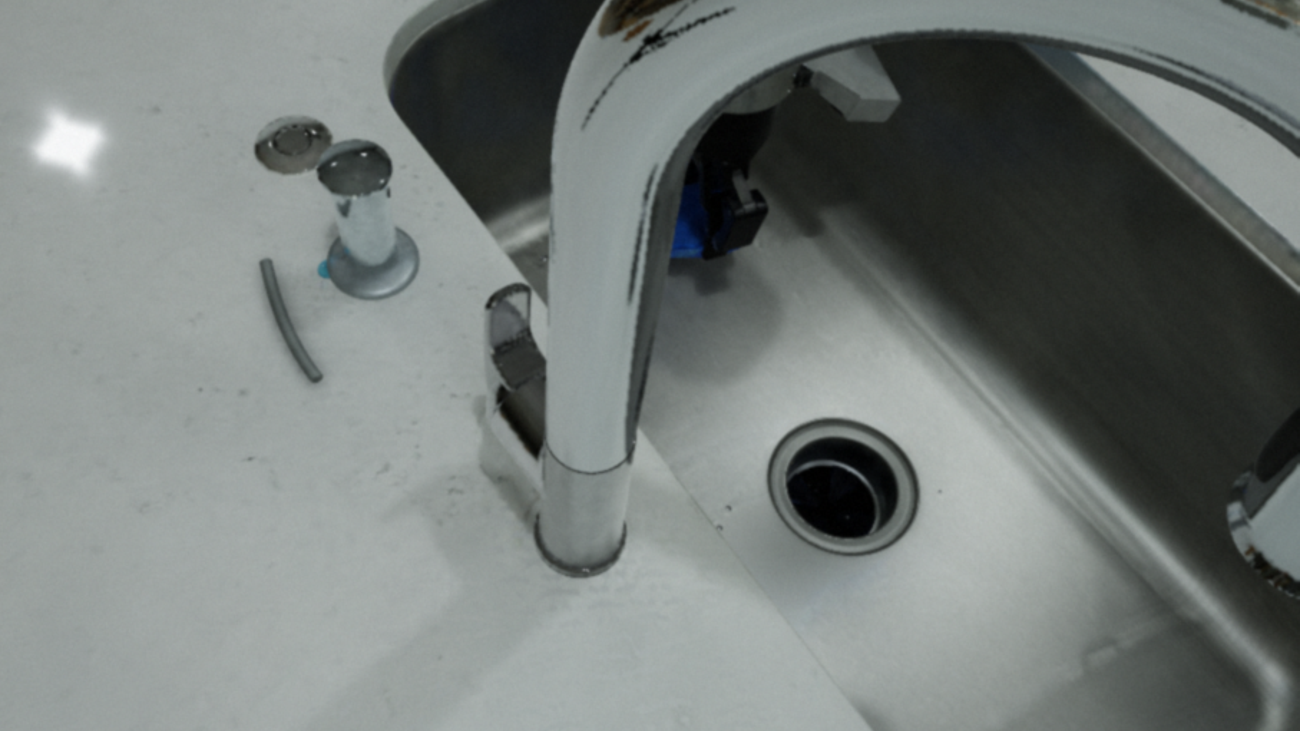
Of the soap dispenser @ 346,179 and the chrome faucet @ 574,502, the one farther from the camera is the soap dispenser.
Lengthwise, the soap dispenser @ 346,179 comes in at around 7.0 centimeters.
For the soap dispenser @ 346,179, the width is 3.1 centimeters.
